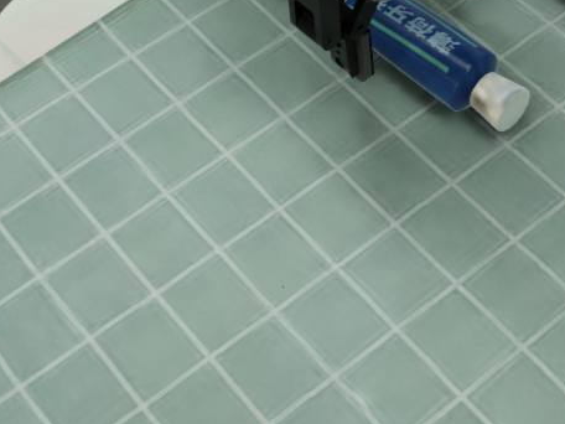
What's the length of the vector from pixel 475,268 to pixel 108,347?
(a) 18 cm (b) 9 cm (c) 2 cm (d) 5 cm
(a)
For this photo, is pixel 122,26 or pixel 108,347 closer to the camera?
(a) pixel 108,347 (b) pixel 122,26
(a)
What's the range from the camera to pixel 118,372?
(a) 103 cm (b) 60 cm (c) 176 cm (d) 35 cm
(b)
How far away from the viewer does pixel 295,194 sit?
(a) 65 cm (b) 220 cm (c) 98 cm (d) 147 cm
(a)
